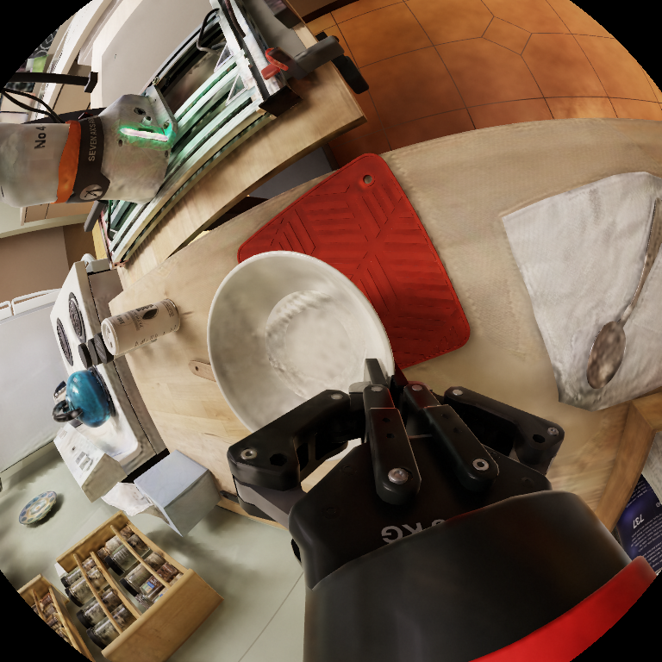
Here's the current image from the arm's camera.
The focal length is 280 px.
[request] Guess how far the white tissue at 123,500 is from the lens. [cm] Reply in plain English.
[reply] Close to 39.7 cm.
[request] Find the real distance, not the image one, between the wooden condiment tray at 635,422 and the metal spoon at 615,340. [cm] Reply in plain English.
[reply] Roughly 9.5 cm.
[request] Which one is closer up, the blue tissue box at 167,481 or the wooden condiment tray at 635,422? Reply in plain English.
[reply] The closer one is the wooden condiment tray.
